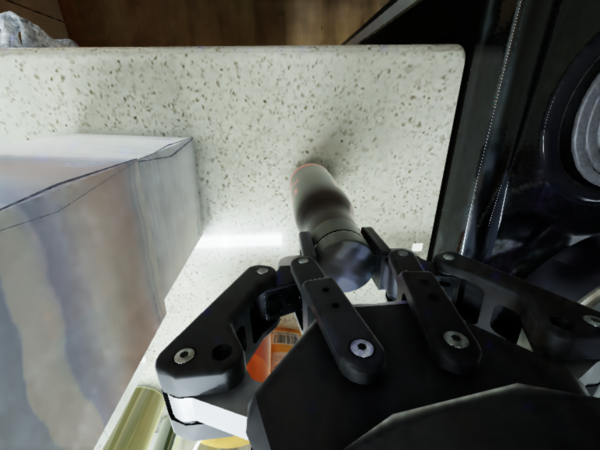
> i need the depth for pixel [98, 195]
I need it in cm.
Somewhere near 12.0 cm.
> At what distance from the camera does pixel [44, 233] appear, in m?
Roughly 0.092 m from the viewpoint.
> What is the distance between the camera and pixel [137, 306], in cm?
That's 15.5 cm.
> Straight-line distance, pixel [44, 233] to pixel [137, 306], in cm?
7.6 cm or so.
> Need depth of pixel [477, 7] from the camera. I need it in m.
I'd say 0.247 m.
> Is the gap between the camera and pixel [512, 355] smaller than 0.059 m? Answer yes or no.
No
